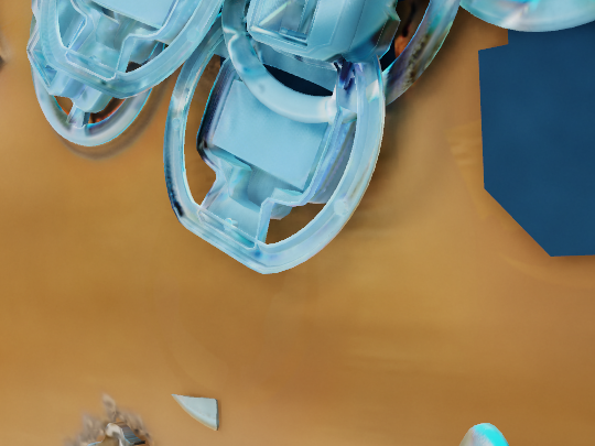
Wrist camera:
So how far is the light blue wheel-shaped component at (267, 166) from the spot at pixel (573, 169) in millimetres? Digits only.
116

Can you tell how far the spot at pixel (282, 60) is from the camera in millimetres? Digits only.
371

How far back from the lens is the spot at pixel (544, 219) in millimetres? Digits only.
302

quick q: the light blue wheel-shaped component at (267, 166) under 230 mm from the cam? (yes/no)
no

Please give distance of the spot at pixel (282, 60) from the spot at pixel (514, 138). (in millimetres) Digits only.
100

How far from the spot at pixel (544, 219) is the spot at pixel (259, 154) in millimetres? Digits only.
113

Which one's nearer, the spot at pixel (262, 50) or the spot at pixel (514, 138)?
spot at pixel (514, 138)

